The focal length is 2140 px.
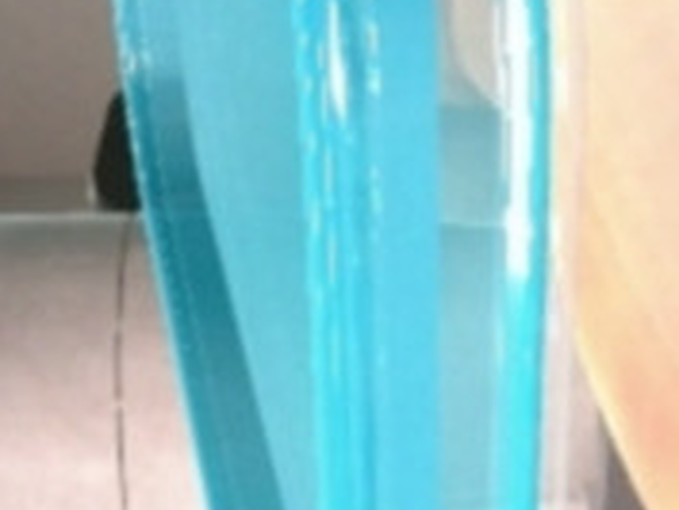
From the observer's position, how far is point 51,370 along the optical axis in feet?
2.00

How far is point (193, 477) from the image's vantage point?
61.4cm

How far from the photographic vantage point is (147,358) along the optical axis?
24.05 inches

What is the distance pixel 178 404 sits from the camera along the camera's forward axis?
609 mm

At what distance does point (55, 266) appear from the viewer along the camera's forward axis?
0.63m
